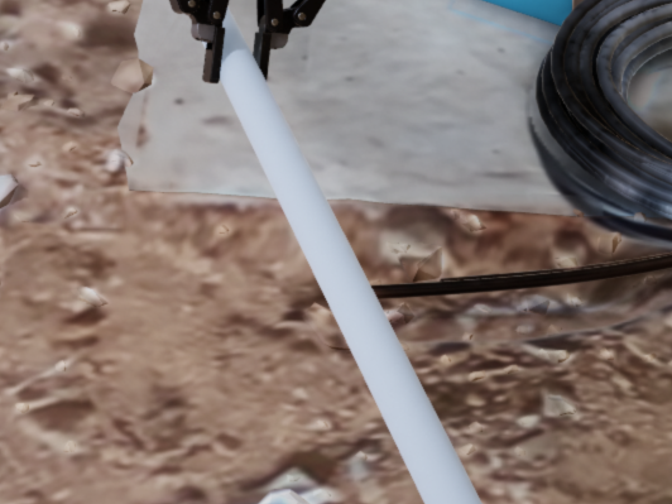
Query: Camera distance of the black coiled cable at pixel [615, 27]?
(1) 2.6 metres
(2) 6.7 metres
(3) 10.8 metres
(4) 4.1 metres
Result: 1
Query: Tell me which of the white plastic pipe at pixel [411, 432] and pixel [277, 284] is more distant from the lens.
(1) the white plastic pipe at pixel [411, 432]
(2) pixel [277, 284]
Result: 2
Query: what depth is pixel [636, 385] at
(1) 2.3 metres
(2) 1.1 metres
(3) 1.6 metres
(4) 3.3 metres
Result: 1
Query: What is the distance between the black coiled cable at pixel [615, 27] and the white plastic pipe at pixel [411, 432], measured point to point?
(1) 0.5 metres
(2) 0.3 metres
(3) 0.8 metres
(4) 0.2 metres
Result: 3
